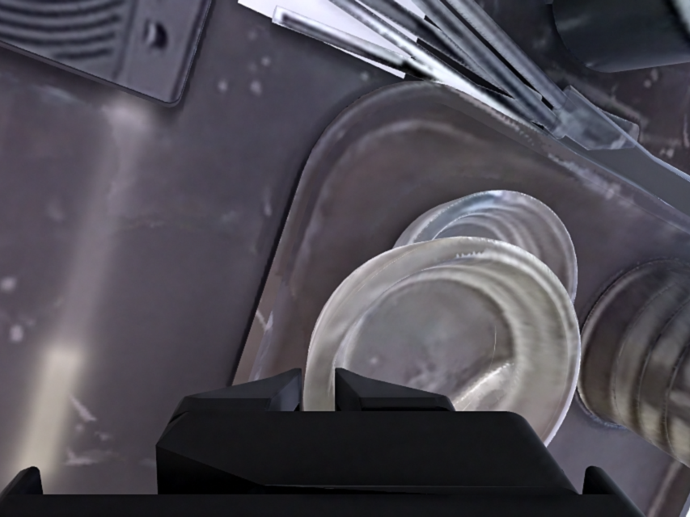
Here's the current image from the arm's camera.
What is the depth value of point x=299, y=465? Close to 8.7 cm.
What is the Euclidean distance between point x=303, y=447 and point x=404, y=259? Roughly 8.0 cm.
What is the distance between the camera and point x=467, y=273? The camera is 18.8 cm from point x=467, y=273.
Is point x=303, y=447 farther from the camera than point x=323, y=151? Nope.
Compute the depth of point x=438, y=220 in camera coordinates. 22.7 cm or so.
